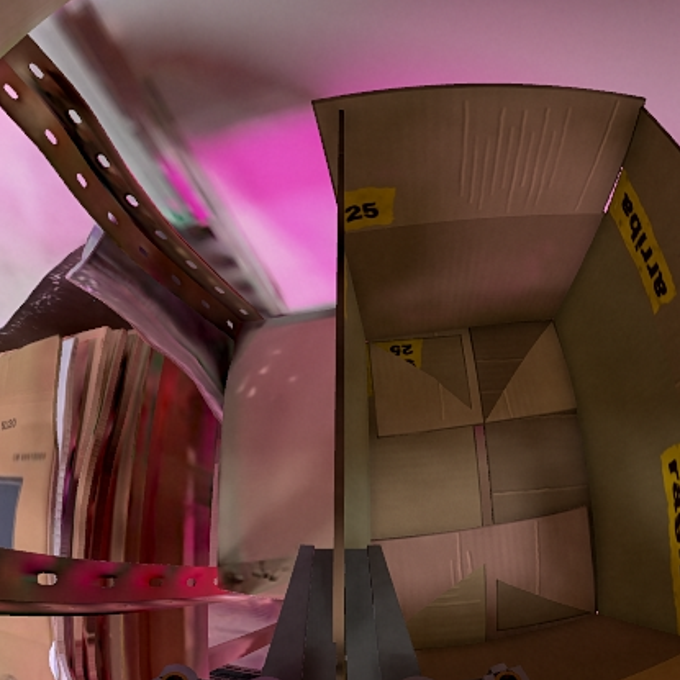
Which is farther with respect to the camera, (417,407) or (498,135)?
(417,407)

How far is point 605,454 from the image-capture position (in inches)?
10.57

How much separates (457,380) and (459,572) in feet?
0.582

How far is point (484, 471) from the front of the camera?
1.123ft

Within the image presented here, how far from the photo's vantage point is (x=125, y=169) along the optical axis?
10.45 inches

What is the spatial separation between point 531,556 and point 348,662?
28.3 cm

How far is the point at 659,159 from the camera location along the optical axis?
0.163m

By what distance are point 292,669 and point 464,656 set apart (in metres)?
0.245

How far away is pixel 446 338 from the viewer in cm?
39.1

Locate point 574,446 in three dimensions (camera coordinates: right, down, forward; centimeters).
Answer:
(22.0, 9.6, 31.5)

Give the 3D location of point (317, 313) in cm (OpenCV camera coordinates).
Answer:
(-2.8, -3.2, 48.3)

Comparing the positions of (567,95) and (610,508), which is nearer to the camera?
(567,95)

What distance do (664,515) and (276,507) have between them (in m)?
0.331

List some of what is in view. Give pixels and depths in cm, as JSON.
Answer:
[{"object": "brown metal shelf rack", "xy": [266, 512], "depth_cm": 35.3}]

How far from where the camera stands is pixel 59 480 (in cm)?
30.6

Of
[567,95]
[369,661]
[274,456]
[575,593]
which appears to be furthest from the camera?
[274,456]

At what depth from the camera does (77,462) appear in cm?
32.8

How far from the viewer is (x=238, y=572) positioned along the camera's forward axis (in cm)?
32.5
